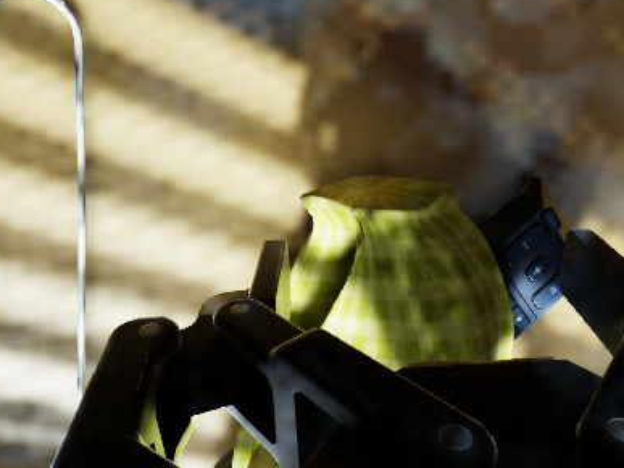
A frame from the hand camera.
Prompt: quick q: the bent wire at [78, 57] under 20 cm from the cam?
a. Yes b. No
Response: a

Prompt: From the viewpoint of this shot, is the point at [342, 8] under 20 cm away?
a. Yes b. No
Response: a

Prompt: Need depth of the point at [136, 26] from the camera.
a. 15.2 cm b. 7.6 cm c. 3.8 cm d. 1.9 cm
Response: a

Prompt: What's the distance to the point at [221, 333] from the camera position?
a. 11.2 cm b. 18.0 cm
Response: a

